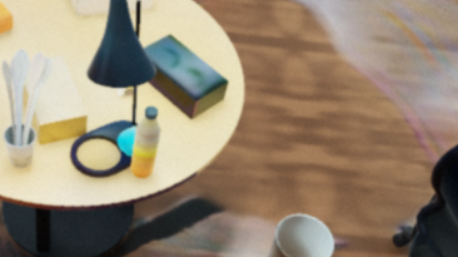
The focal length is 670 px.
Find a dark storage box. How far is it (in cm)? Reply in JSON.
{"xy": [195, 75], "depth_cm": 190.1}
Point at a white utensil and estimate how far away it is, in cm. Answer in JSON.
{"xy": [36, 69], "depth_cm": 161.9}
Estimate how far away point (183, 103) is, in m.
1.88
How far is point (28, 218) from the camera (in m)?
2.45
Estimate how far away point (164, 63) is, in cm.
191.3
